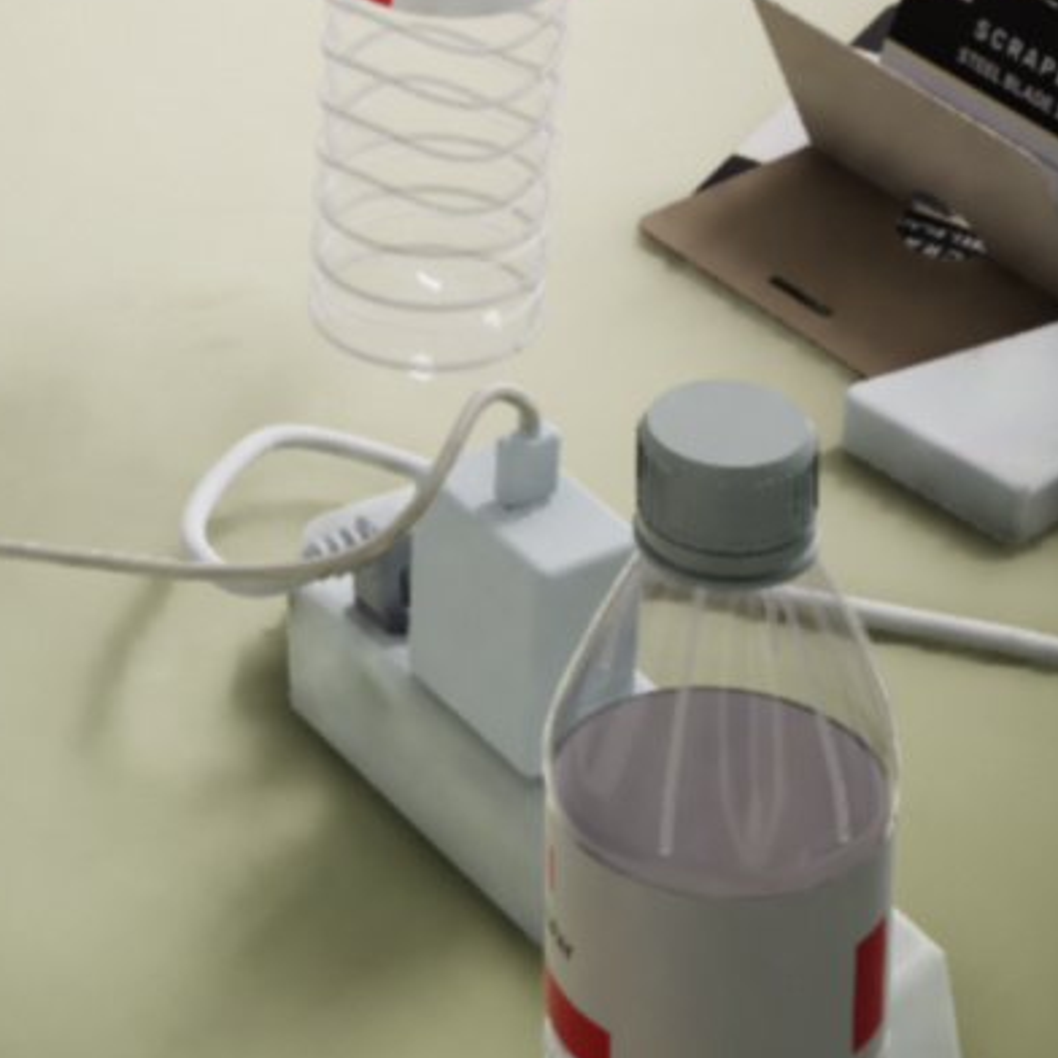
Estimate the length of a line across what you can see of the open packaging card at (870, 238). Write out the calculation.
Actual size: about 7.4 cm
Opposite edges: (809, 341), (950, 105)
Apparent size = sqrt((950 - 809)^2 + (341 - 105)^2) = 275 px
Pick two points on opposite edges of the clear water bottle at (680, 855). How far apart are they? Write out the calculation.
Actual size: about 6.2 cm
Opposite edges: (545, 855), (895, 855)
Apparent size = 895 - 545 = 350 px
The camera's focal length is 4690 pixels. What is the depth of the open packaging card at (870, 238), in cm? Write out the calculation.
Depth = focal length * actual size / apparent size = 4690 * 7.4 / 275 = 126.2 cm
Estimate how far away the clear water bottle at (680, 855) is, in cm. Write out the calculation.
Depth = focal length * actual size / apparent size = 4690 * 6.2 / 350 = 83.1 cm
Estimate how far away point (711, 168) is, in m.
1.339
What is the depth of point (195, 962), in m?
1.040
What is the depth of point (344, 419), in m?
1.225
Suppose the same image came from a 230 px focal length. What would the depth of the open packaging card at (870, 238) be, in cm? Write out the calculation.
Depth = focal length * actual size / apparent size = 230 * 7.4 / 275 = 6.2 cm
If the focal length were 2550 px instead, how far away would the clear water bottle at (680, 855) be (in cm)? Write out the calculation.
Depth = focal length * actual size / apparent size = 2550 * 6.2 / 350 = 45.2 cm
